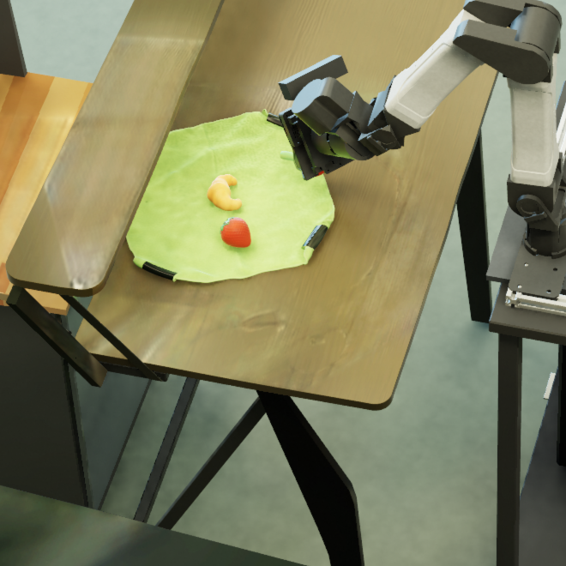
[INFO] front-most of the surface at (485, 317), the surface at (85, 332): The surface at (85, 332)
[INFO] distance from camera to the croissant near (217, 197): 4.5m
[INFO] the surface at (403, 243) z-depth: 4.4m
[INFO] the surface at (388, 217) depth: 4.5m
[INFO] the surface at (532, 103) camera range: 4.2m
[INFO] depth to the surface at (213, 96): 4.6m
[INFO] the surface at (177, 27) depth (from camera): 4.6m
